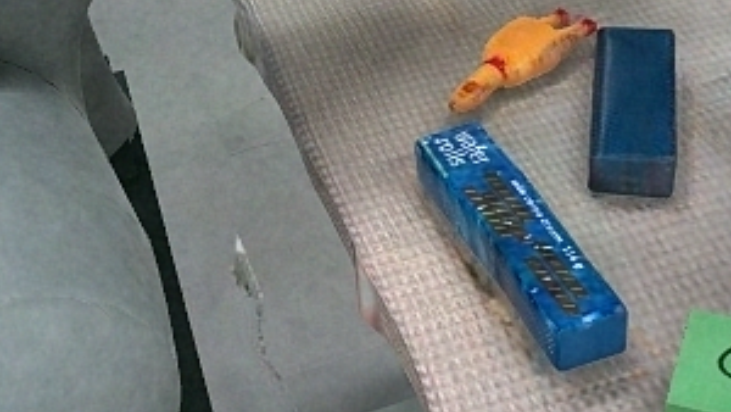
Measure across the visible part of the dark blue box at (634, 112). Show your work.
Real size ≈ 5.8 cm
Edges: (592, 112), (676, 112)
Apparent size = 676 - 592 = 84 px
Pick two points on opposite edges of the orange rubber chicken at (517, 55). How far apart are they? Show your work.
Real size ≈ 4.7 cm
Edges: (503, 27), (529, 80)
Apparent size = √((529 - 503)² + (80 - 27)²) = 59 px
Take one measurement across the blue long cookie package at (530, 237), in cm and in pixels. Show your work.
Real size ≈ 5.7 cm
Edges: (487, 270), (557, 218)
Apparent size = √((557 - 487)² + (270 - 218)²) = 87 px
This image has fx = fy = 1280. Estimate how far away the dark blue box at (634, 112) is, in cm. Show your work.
Depth = focal length · real size / apparent size = 1280 · 5.8 / 84 = 88.4 cm
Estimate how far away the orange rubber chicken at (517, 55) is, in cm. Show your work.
Depth = focal length · real size / apparent size = 1280 · 4.7 / 59 = 102.0 cm
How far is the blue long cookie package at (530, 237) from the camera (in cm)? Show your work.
Depth = focal length · real size / apparent size = 1280 · 5.7 / 87 = 83.9 cm
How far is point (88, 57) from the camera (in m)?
0.932
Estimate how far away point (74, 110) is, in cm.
40.2
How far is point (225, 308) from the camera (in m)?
1.848
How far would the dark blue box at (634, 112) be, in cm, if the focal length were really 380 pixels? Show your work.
Depth = focal length · real size / apparent size = 380 · 5.8 / 84 = 26.2 cm
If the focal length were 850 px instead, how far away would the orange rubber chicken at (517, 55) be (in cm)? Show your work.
Depth = focal length · real size / apparent size = 850 · 4.7 / 59 = 67.7 cm
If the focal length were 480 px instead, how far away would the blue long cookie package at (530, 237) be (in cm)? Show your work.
Depth = focal length · real size / apparent size = 480 · 5.7 / 87 = 31.4 cm
